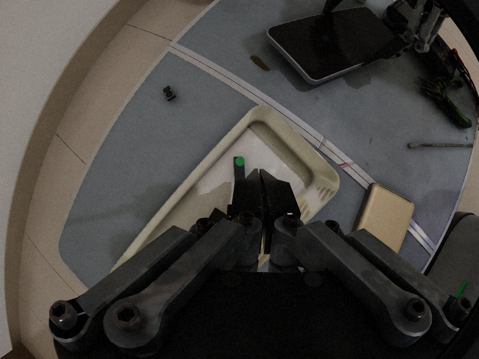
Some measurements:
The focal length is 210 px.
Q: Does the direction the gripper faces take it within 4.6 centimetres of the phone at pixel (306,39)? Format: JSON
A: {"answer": false}
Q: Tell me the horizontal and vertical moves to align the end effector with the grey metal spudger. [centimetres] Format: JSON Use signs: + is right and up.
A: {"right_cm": 26.5, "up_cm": 1.7}
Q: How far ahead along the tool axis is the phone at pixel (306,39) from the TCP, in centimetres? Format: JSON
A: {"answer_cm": 9.0}
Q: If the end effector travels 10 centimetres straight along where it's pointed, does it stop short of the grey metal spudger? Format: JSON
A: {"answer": false}
